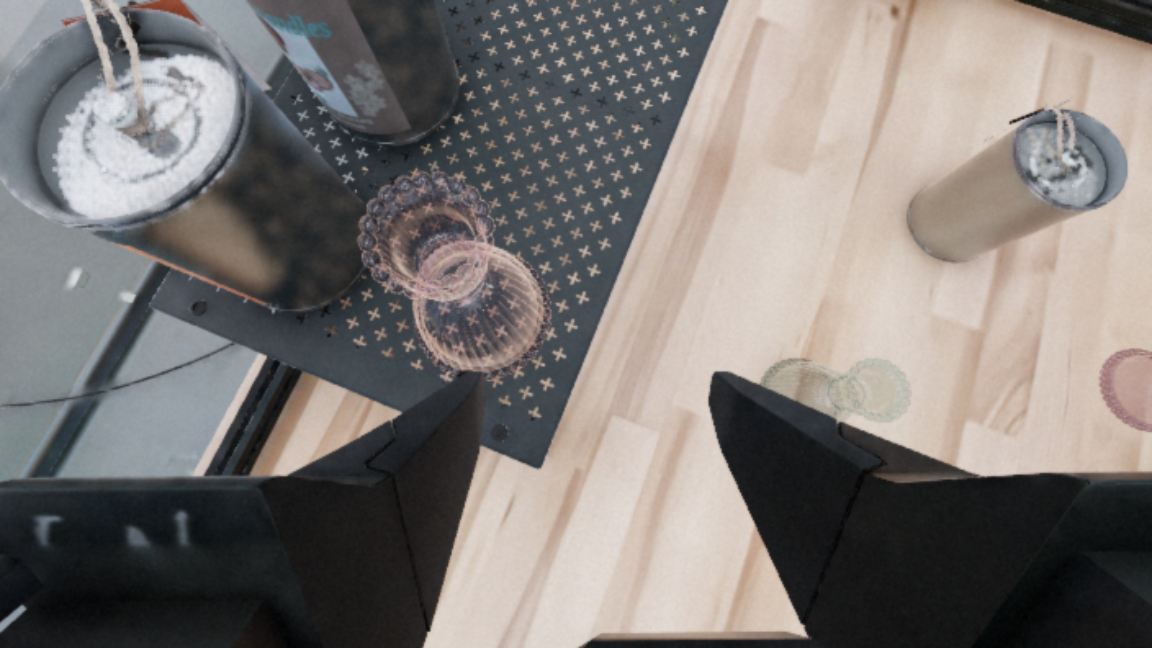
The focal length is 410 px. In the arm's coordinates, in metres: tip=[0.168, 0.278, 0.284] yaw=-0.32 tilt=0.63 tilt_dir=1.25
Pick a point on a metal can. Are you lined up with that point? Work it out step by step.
Metal can: pixel (228, 239)
Spot straight below the gripper: (575, 414)
Gap right in the image ≈ -0.127 m
Gap up in the image ≈ 0.055 m
Image right, in the arm's axes = (cos(yaw), sin(yaw)) = (cos(-0.32), sin(-0.32)) = (0.949, -0.315)
Image up, in the arm's axes = (-sin(yaw), cos(yaw)) = (0.315, 0.949)
Move = gap right × image right + gap up × image up = -0.127 × (0.949, -0.315) + 0.055 × (0.315, 0.949) = (-0.103, 0.092) m
Goal = tip + move = (0.168, 0.278) + (-0.103, 0.092) = (0.065, 0.370) m
Distance to move = √((-0.103)² + 0.092²) = 0.138 m
Lined up (within 0.02 m)? 0.138 ≥ 0.02, so no
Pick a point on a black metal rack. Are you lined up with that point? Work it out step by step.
Black metal rack: pixel (511, 442)
Spot straight below the gripper: (575, 414)
Gap right in the image ≈ -0.035 m
Gap up in the image ≈ -0.018 m
Image right, in the arm's axes = (cos(yaw), sin(yaw)) = (cos(-0.32), sin(-0.32)) = (0.949, -0.315)
Image up, in the arm's axes = (-sin(yaw), cos(yaw)) = (0.315, 0.949)
Move = gap right × image right + gap up × image up = -0.035 × (0.949, -0.315) + (-0.018) × (0.315, 0.949) = (-0.039, -0.006) m
Goal = tip + move = (0.168, 0.278) + (-0.039, -0.006) = (0.129, 0.272) m
Distance to move = √((-0.039)² + (-0.006)²) = 0.039 m
Lined up (within 0.02 m)? 0.039 ≥ 0.02, so no
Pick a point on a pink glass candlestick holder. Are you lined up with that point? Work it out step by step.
Pink glass candlestick holder: pixel (439, 226)
Spot straight below the gripper: (575, 414)
Gap right in the image ≈ -0.052 m
Gap up in the image ≈ 0.058 m
Image right, in the arm's axes = (cos(yaw), sin(yaw)) = (cos(-0.32), sin(-0.32)) = (0.949, -0.315)
Image up, in the arm's axes = (-sin(yaw), cos(yaw)) = (0.315, 0.949)
Move = gap right × image right + gap up × image up = -0.052 × (0.949, -0.315) + 0.058 × (0.315, 0.949) = (-0.031, 0.071) m
Goal = tip + move = (0.168, 0.278) + (-0.031, 0.071) = (0.137, 0.349) m
Distance to move = √((-0.031)² + 0.071²) = 0.077 m
Lined up (within 0.02 m)? 0.077 ≥ 0.02, so no
